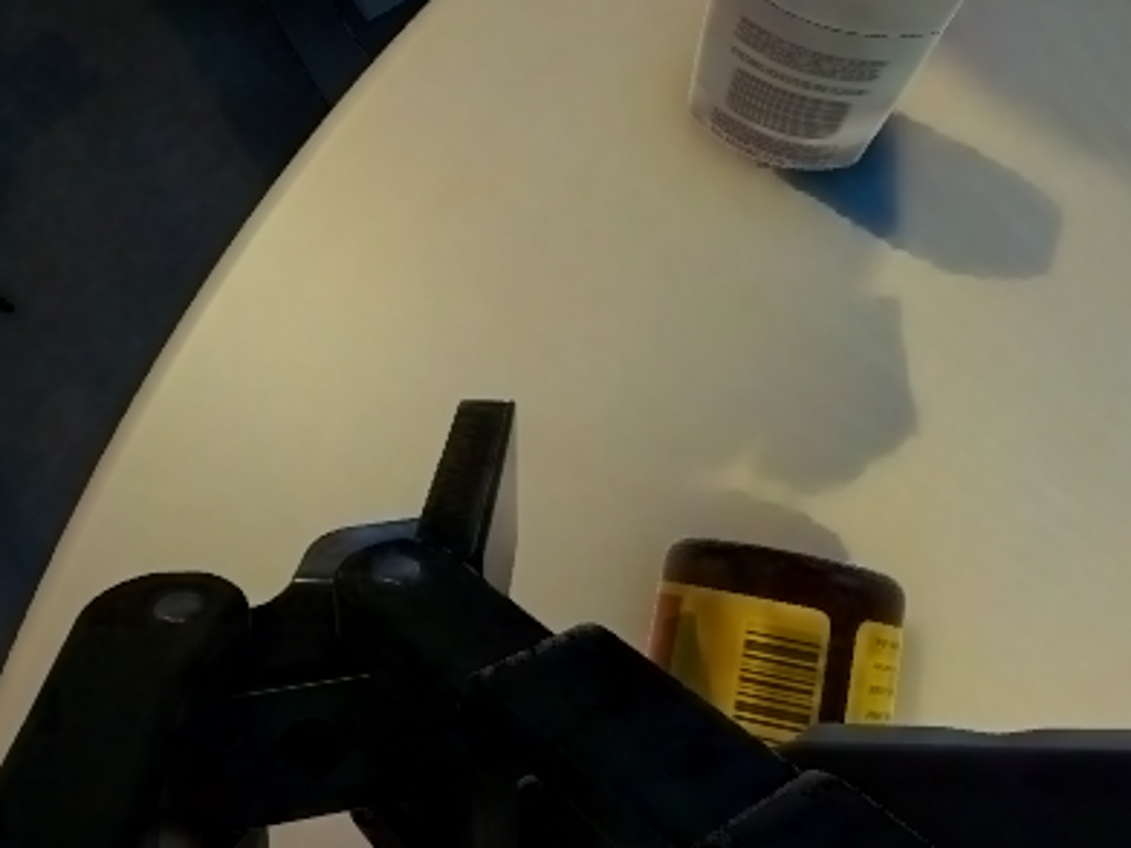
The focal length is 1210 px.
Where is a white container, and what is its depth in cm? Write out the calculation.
Pixel: (750, 82)
Edge pixels: (699, 43), (890, 110)
Size in pixels = √((890 - 699)² + (110 - 43)²) = 202 px
Real size ≈ 4.4 cm
Distance = focal length · real size / size in pixels = 1210 · 4.4 / 202 = 26.4 cm
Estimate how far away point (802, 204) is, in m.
0.29
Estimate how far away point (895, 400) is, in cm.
28.3
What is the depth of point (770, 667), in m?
0.22
